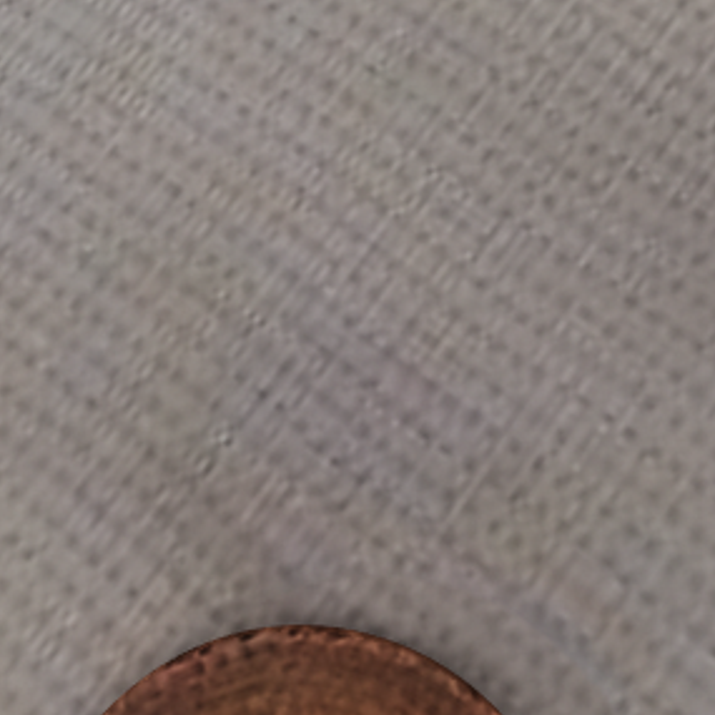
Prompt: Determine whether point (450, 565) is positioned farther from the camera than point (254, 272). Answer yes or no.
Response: no

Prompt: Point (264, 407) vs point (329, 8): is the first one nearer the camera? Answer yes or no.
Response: yes

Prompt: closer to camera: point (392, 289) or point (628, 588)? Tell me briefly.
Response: Going with point (628, 588).

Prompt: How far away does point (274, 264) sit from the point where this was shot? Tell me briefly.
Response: 7.7 in or so.

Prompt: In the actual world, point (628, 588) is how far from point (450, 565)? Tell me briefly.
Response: Roughly 2.0 in in a straight line.

